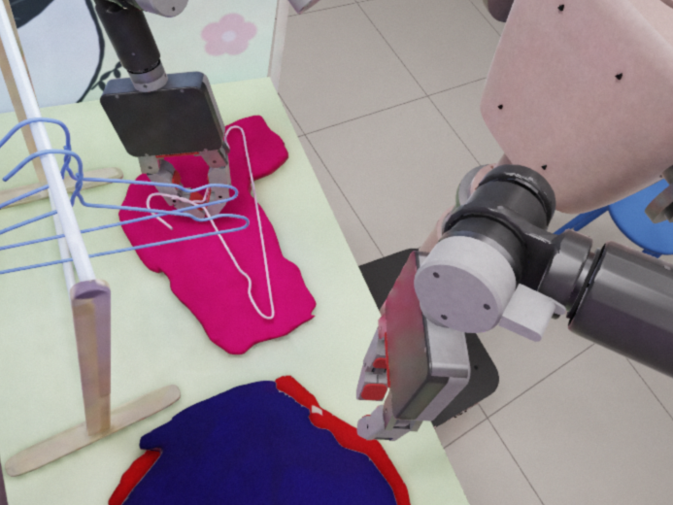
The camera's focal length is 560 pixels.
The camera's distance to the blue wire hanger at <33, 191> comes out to 610 millimetres.
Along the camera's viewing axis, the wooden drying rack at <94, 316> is 497 millimetres out.
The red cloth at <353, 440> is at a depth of 888 millimetres.
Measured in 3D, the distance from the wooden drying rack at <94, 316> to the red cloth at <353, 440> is 517 millimetres.
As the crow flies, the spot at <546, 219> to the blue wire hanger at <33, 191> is 520 millimetres.
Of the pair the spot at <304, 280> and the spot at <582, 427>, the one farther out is the spot at <582, 427>.
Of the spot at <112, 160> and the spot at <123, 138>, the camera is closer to the spot at <123, 138>.
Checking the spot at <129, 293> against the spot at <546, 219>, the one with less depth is the spot at <546, 219>.
